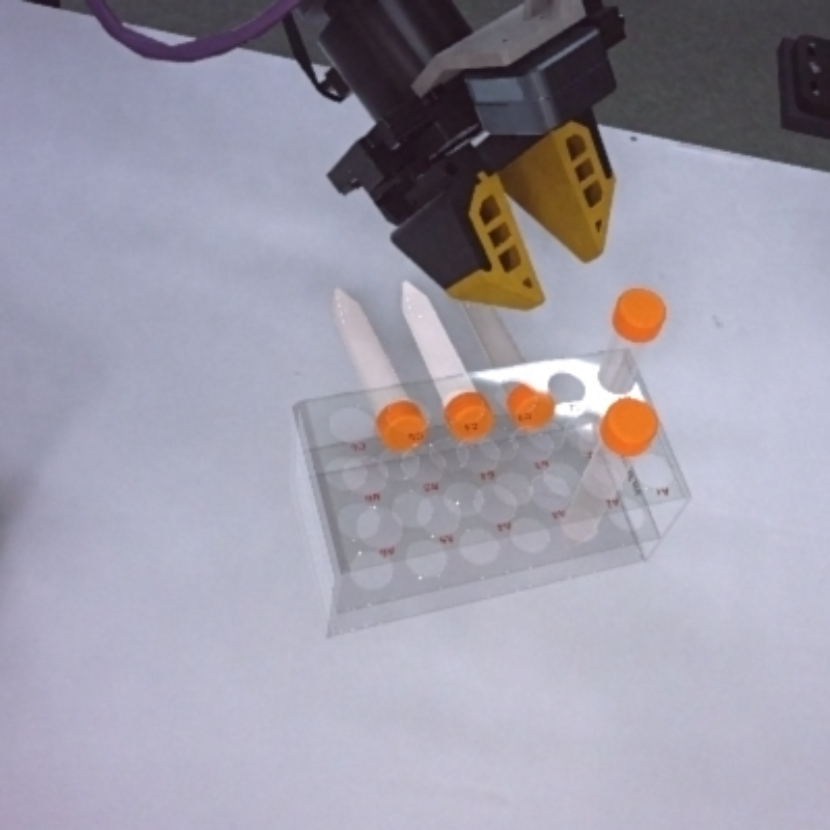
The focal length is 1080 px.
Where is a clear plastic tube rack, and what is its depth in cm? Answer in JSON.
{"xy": [478, 503], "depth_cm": 51.1}
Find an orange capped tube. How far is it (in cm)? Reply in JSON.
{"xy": [351, 335], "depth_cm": 51.9}
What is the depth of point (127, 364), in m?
0.51
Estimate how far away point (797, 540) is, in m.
0.55
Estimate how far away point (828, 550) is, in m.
0.55
